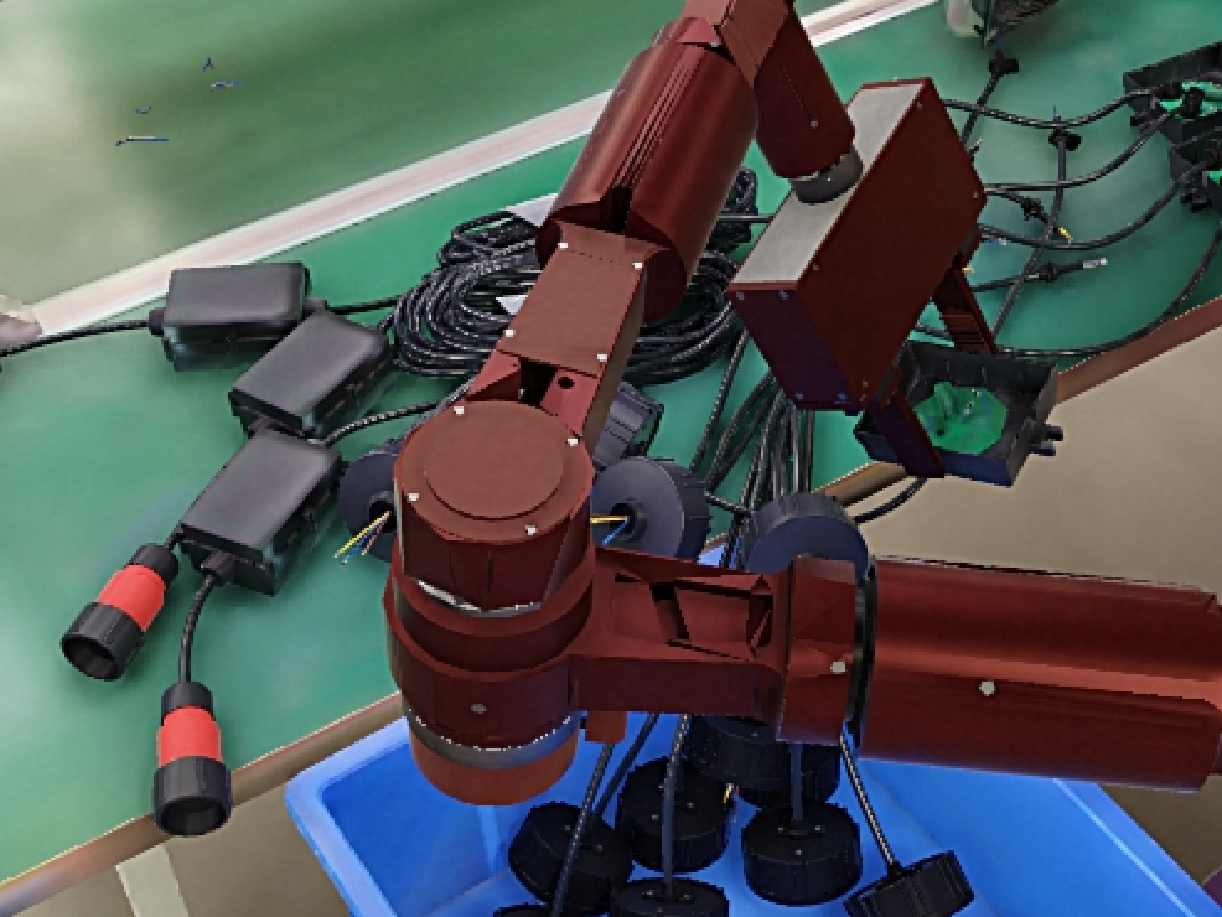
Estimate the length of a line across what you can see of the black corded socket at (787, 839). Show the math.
Physical span ≈ 7.1 cm
Opposite edges: (743, 872), (837, 804)
Span in the image = √((837 - 743)² + (872 - 804)²) = 116 px
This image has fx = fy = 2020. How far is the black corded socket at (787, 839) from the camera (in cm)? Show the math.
Depth = focal length × physical span / span in the image = 2020 × 7.1 / 116 = 123.6 cm
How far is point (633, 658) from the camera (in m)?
0.69
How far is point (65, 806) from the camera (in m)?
1.07
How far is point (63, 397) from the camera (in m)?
1.30
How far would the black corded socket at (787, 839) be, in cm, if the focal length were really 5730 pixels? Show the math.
Depth = focal length × physical span / span in the image = 5730 × 7.1 / 116 = 350.7 cm
